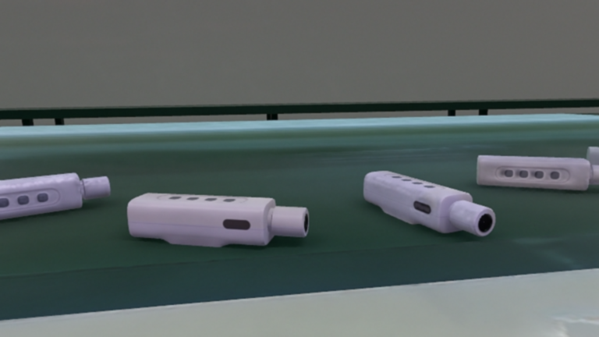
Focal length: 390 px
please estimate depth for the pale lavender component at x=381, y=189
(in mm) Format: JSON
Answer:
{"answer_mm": 153}
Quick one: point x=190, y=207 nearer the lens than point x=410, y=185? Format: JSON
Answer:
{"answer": true}
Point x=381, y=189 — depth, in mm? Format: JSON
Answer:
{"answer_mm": 153}
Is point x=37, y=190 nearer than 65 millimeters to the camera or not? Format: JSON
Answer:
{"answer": false}
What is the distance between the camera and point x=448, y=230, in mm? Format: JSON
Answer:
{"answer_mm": 126}
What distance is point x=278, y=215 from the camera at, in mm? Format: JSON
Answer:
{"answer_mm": 117}
